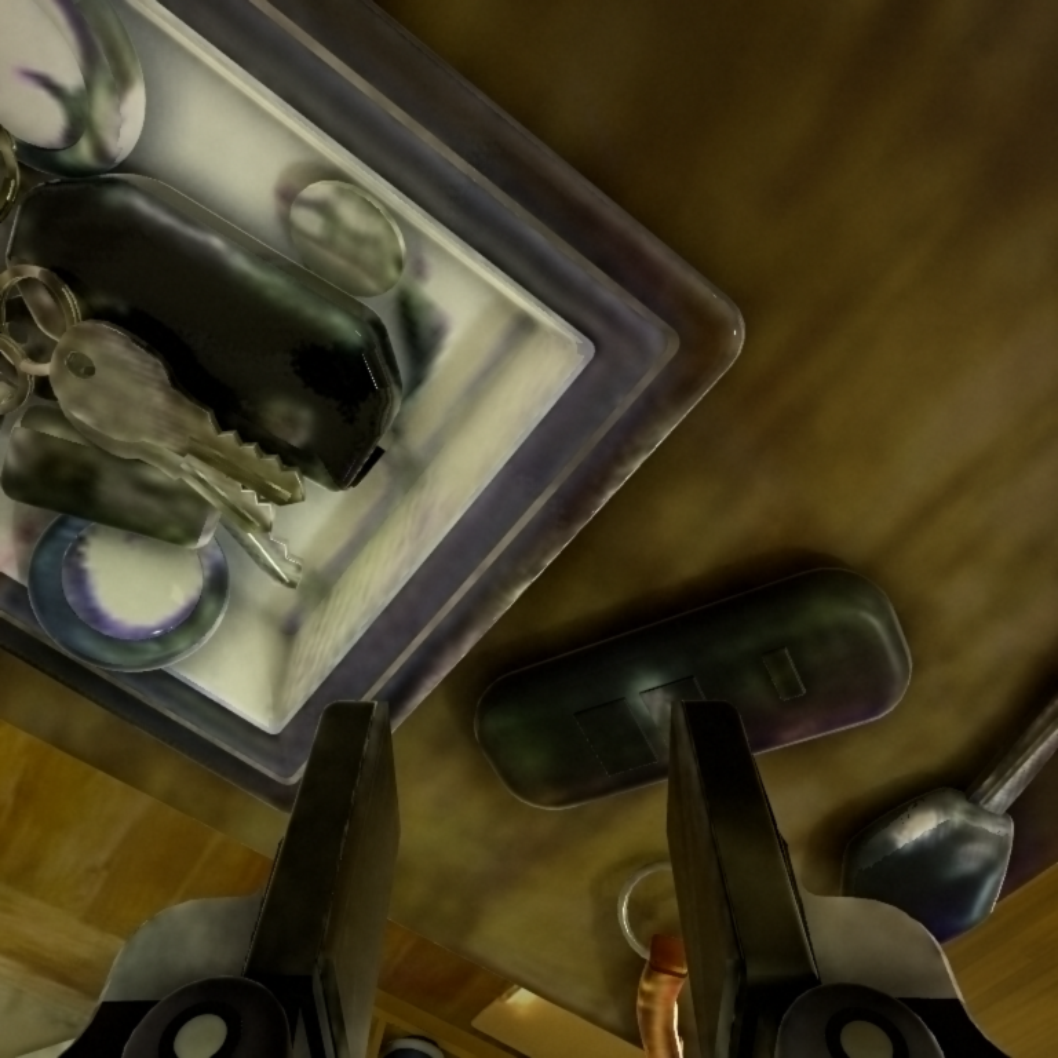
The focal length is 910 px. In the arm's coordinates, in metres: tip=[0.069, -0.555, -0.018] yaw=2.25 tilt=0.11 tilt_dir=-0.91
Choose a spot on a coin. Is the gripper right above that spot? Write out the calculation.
Coin: pixel (346, 216)
Where the gripper would land: (564, 538)
Error right in the picture: about -0.037 m
Error up in the picture: about 0.051 m
Picture right, in the arm's axes = (cos(yaw), sin(yaw)) = (cos(2.25), sin(2.25)) = (-0.628, 0.778)
Picture up, in the arm's axes = (-sin(yaw), cos(yaw)) = (-0.778, -0.628)
Move = error right * picture right + error up * picture up = -0.037 * (-0.628, 0.778) + 0.051 * (-0.778, -0.628) = (-0.016, -0.061) m
Goal = tip + move = (0.069, -0.555) + (-0.016, -0.061) = (0.053, -0.616) m
Length of the move = sqrt((-0.016)^2 + (-0.061)^2) = 0.063 m
Lined up (within 0.02 m)? 0.063 >= 0.02, so no
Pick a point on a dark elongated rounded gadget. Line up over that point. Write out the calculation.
Dark elongated rounded gadget: pixel (853, 675)
Where the gripper would land: (564, 538)
Error right in the picture: about 0.058 m
Error up in the picture: about -0.035 m
Picture right, in the arm's axes = (cos(yaw), sin(yaw)) = (cos(2.25), sin(2.25)) = (-0.628, 0.778)
Picture up, in the arm's axes = (-sin(yaw), cos(yaw)) = (-0.778, -0.628)
Move = error right * picture right + error up * picture up = 0.058 * (-0.628, 0.778) + (-0.035) * (-0.778, -0.628) = (-0.009, 0.067) m
Goal = tip + move = (0.069, -0.555) + (-0.009, 0.067) = (0.060, -0.488) m
Length of the move = sqrt((-0.009)^2 + 0.067^2) = 0.068 m
Lined up to begin with (within 0.02 m)? 0.068 >= 0.02, so no
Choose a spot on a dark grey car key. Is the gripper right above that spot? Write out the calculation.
Dark grey car key: pixel (956, 880)
Where the gripper would land: (564, 538)
Error right in the picture: about 0.090 m
Error up in the picture: about -0.091 m
Picture right, in the arm's axes = (cos(yaw), sin(yaw)) = (cos(2.25), sin(2.25)) = (-0.628, 0.778)
Picture up, in the arm's axes = (-sin(yaw), cos(yaw)) = (-0.778, -0.628)
Move = error right * picture right + error up * picture up = 0.090 * (-0.628, 0.778) + (-0.091) * (-0.778, -0.628) = (0.014, 0.127) m
Goal = tip + move = (0.069, -0.555) + (0.014, 0.127) = (0.083, -0.428) m
Length of the move = sqrt(0.014^2 + 0.127^2) = 0.128 m
Lined up (within 0.02 m)? 0.128 >= 0.02, so no
